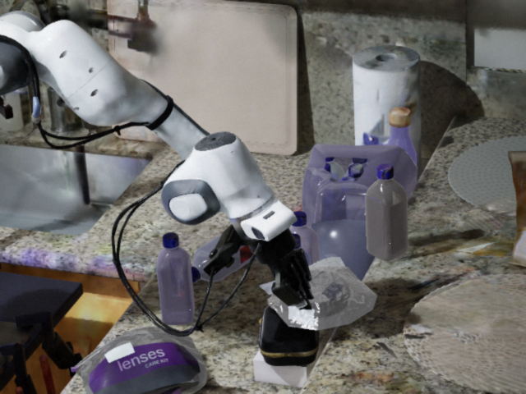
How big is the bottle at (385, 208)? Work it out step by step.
Physical size ≈ 15.6 cm
Opposite edges: (385, 179), (387, 260)
Size in the image = sqrt((387 - 385)^2 + (260 - 179)^2) = 81 px
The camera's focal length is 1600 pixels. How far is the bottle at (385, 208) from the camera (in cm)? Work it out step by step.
Distance from the camera = focal length * physical size / size in the image = 1600 * 15.6 / 81 = 308.1 cm
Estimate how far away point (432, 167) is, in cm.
328.5
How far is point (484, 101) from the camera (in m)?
3.474
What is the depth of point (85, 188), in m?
3.802
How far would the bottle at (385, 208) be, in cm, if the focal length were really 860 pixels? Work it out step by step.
Distance from the camera = focal length * physical size / size in the image = 860 * 15.6 / 81 = 165.6 cm
